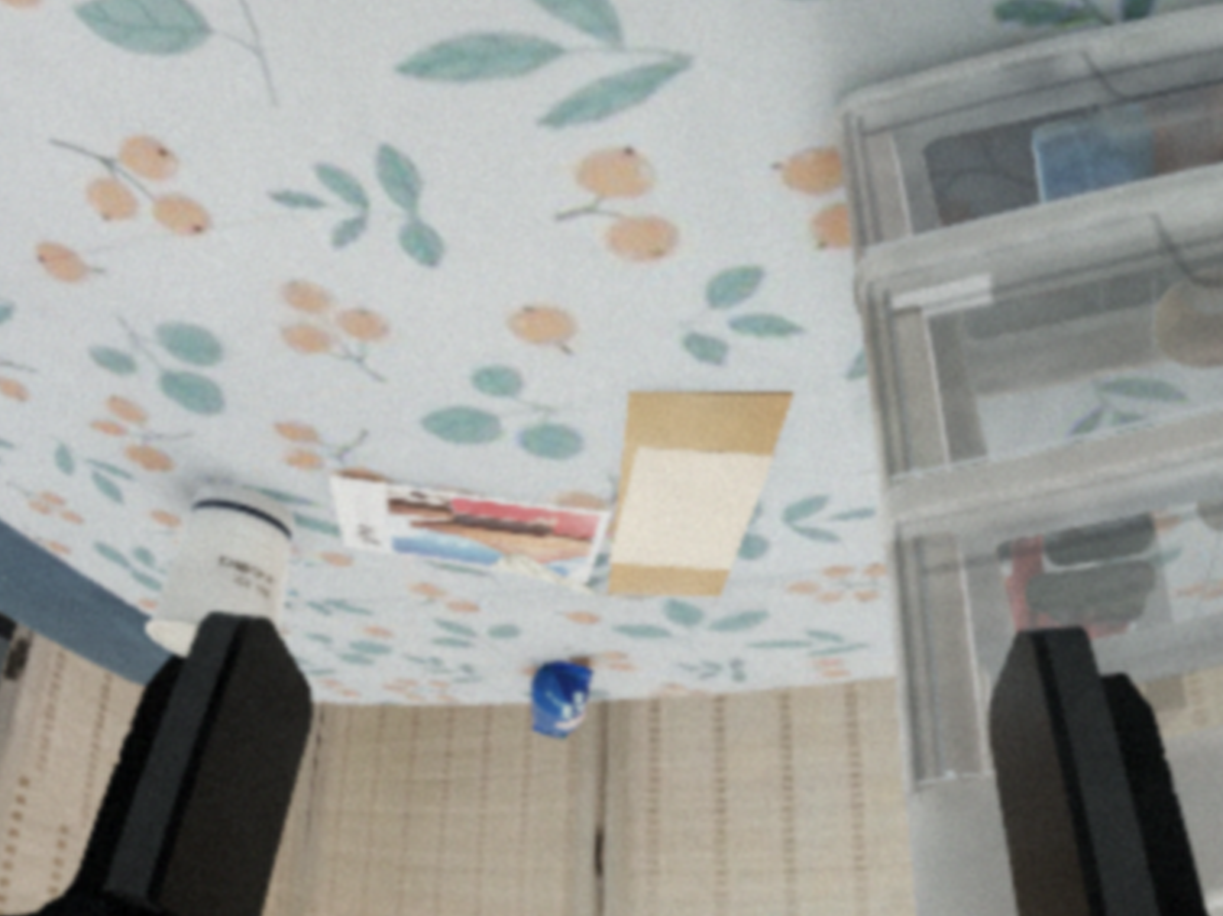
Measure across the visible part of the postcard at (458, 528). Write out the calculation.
Real size ≈ 14.0 cm
Endpoints: (336, 513), (598, 547)
Size in pixels = √((598 − 336)² + (547 − 513)²) = 264 px
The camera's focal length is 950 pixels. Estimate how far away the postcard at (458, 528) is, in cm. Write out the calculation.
Distance = focal length × real size ÷ size in pixels = 950 × 14.0 ÷ 264 = 50.4 cm
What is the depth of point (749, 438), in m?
0.401
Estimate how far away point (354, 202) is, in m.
0.287
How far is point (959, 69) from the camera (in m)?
0.244
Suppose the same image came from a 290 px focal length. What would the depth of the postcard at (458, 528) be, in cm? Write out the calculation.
Distance = focal length × real size ÷ size in pixels = 290 × 14.0 ÷ 264 = 15.4 cm
